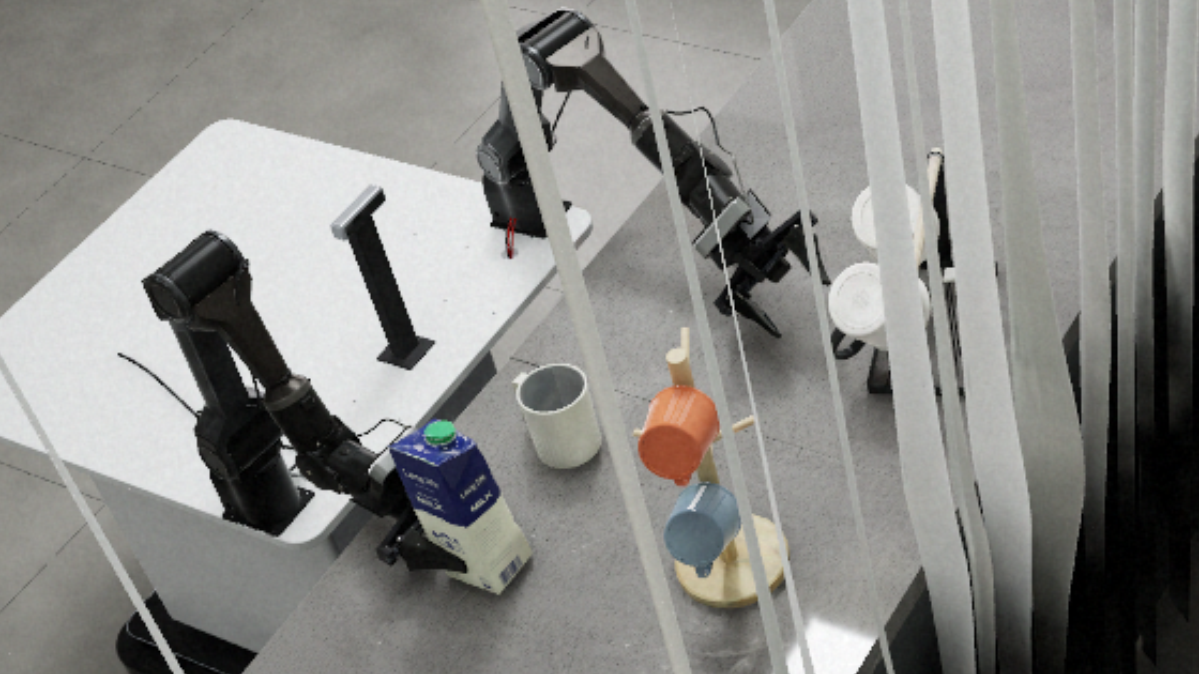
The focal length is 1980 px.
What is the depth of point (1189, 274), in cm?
252.2
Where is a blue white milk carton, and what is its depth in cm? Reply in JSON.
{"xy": [448, 510], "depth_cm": 212.1}
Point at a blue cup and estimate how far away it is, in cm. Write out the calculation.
Position in the image: (699, 516)
Edge pixels: (677, 560), (726, 488)
Apparent size = √((726 - 677)² + (560 - 488)²) = 87 px
Real size ≈ 9.5 cm
Distance from the camera = focal length × real size / apparent size = 1980 × 9.5 / 87 = 216.2 cm
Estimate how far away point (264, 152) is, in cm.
302.4
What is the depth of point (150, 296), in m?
2.171
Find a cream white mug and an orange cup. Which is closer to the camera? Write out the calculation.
Cream white mug: at (568, 435), depth ≈ 228.7 cm
Orange cup: at (669, 437), depth ≈ 191.4 cm
Comparison: 191.4 < 228.7
Answer: orange cup
